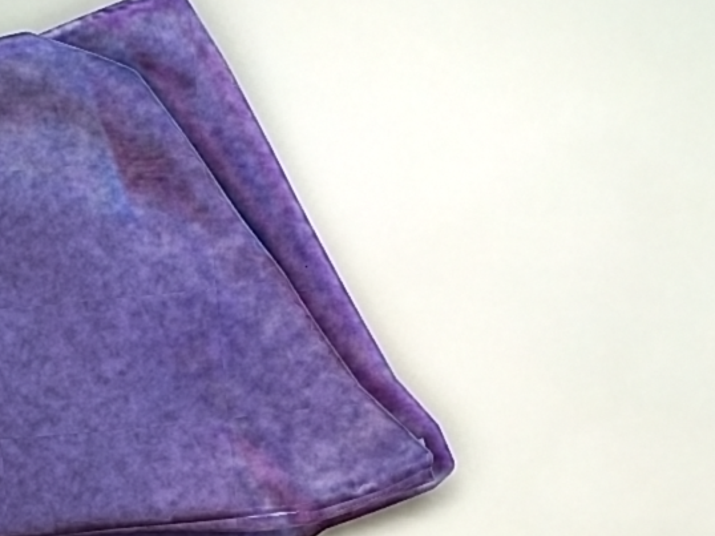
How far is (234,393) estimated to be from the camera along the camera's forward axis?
0.868m

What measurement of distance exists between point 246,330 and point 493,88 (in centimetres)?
8.6

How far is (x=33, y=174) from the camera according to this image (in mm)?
873

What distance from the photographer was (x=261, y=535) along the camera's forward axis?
2.860 ft

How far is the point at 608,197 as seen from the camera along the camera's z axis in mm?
898

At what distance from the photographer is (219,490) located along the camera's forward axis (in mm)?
863

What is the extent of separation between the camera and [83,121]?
87.4 cm

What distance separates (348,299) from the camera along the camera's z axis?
34.81 inches

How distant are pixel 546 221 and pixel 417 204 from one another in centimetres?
3.0

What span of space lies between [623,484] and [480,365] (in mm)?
43

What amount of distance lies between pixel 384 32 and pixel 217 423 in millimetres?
105

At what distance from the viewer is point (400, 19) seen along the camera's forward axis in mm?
906

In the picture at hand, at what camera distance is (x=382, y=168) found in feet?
2.943

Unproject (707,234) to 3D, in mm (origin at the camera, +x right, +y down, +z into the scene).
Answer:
(82, -8, 897)

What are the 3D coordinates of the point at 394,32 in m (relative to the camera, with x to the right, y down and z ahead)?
(0.009, -0.055, 0.905)

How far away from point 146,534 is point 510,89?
13.6cm

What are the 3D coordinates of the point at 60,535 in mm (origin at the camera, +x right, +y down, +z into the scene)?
(-67, 60, 868)

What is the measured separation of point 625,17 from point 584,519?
12.0 cm
